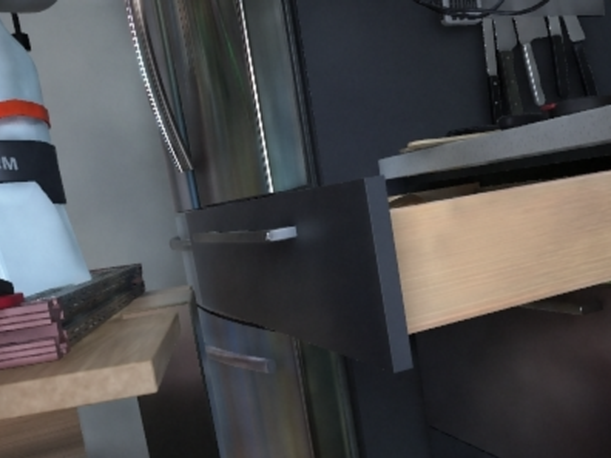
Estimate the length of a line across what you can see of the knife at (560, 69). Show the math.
Actual size: about 16.2 cm
Endpoints: (553, 17), (564, 98)
Apparent size = sqrt((564 - 553)^2 + (98 - 17)^2) = 82 px
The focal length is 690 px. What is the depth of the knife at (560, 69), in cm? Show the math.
Depth = focal length * actual size / apparent size = 690 * 16.2 / 82 = 136.3 cm
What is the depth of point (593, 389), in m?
0.905
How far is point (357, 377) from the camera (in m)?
1.296
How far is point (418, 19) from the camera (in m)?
1.293
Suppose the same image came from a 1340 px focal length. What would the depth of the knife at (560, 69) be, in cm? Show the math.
Depth = focal length * actual size / apparent size = 1340 * 16.2 / 82 = 264.7 cm
